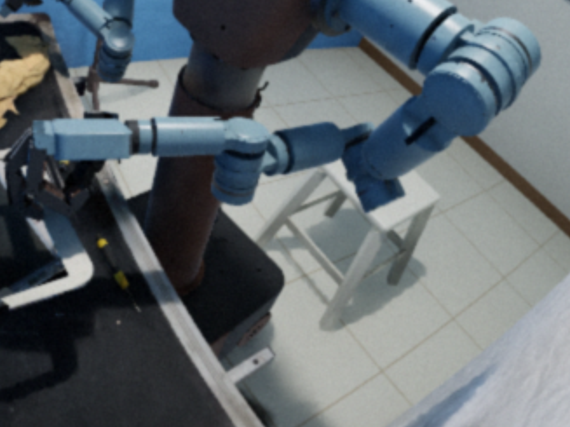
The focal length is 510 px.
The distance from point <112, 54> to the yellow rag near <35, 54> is 8.6 inches.
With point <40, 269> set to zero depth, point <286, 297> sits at 40.6 inches.
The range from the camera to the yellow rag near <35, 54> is 37.5 inches.
